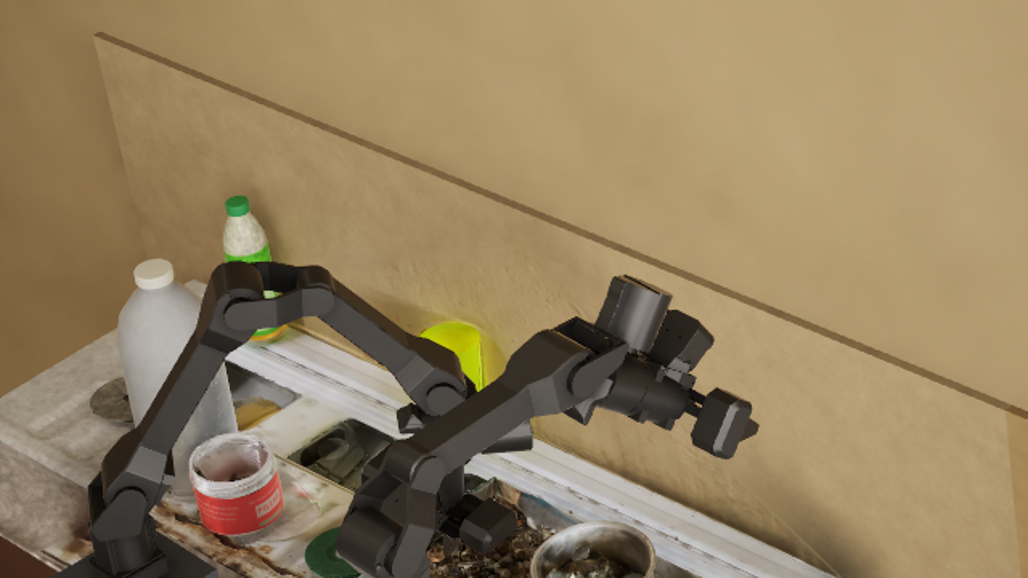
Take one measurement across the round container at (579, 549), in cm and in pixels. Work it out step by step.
Physical span ~ 13.2 cm
Endpoints: (536, 549), (654, 549)
Apparent span = 654 - 536 = 118 px
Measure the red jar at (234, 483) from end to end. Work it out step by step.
Physical span ~ 12.9 cm
Endpoints: (225, 433), (245, 534)
Apparent span = sqrt((245 - 225)**2 + (534 - 433)**2) = 103 px
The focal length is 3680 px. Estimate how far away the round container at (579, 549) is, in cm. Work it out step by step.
Depth = focal length * physical span / apparent span = 3680 * 13.2 / 118 = 411.7 cm
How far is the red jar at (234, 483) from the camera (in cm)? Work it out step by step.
Depth = focal length * physical span / apparent span = 3680 * 12.9 / 103 = 460.9 cm
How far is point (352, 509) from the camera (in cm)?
350.0
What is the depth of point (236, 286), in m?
3.939
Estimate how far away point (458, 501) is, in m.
4.149
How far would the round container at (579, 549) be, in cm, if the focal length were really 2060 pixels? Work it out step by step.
Depth = focal length * physical span / apparent span = 2060 * 13.2 / 118 = 230.4 cm
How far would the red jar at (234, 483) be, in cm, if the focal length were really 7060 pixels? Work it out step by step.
Depth = focal length * physical span / apparent span = 7060 * 12.9 / 103 = 884.2 cm
